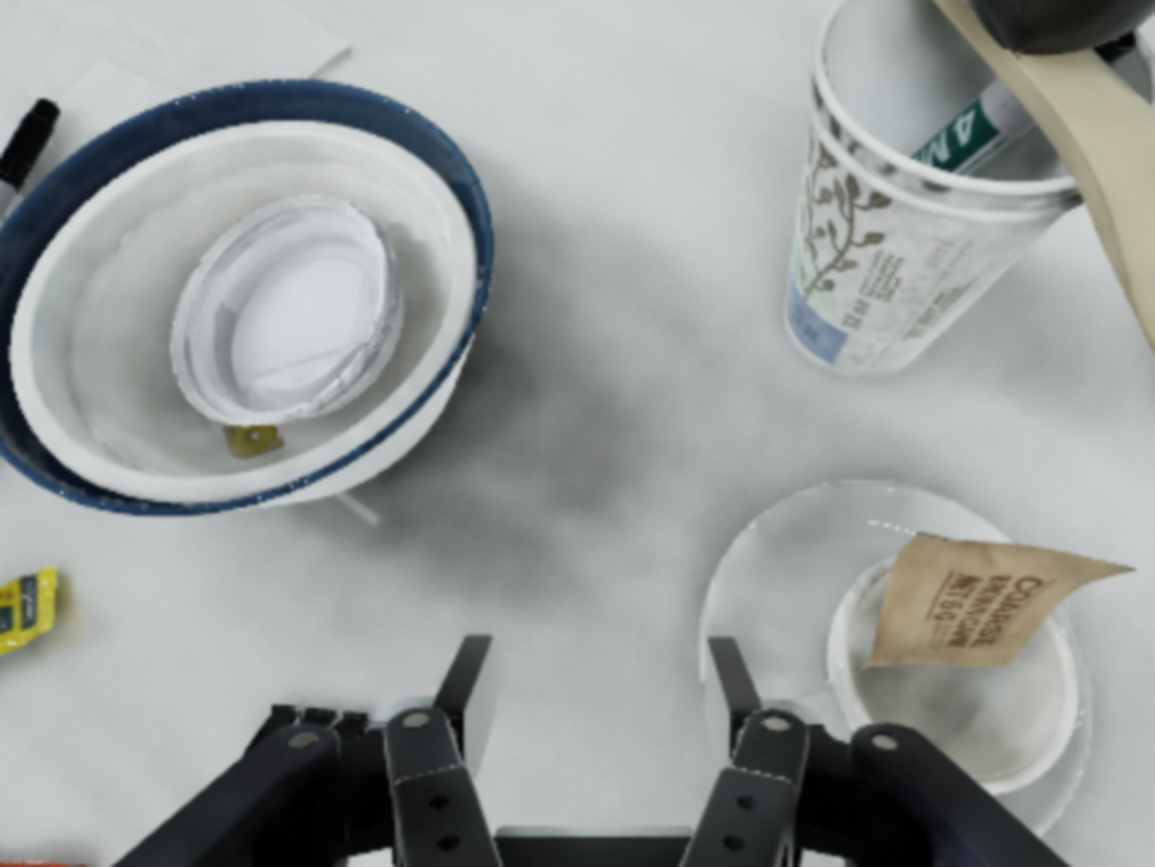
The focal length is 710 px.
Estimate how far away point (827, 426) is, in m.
0.28
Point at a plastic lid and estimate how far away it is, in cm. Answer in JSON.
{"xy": [278, 283], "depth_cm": 28.8}
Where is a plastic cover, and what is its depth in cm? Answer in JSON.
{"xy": [374, 363], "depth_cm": 26.1}
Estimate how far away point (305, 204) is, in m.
0.27
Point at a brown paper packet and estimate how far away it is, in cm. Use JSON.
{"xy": [1008, 580], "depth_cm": 17.4}
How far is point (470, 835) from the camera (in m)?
0.10
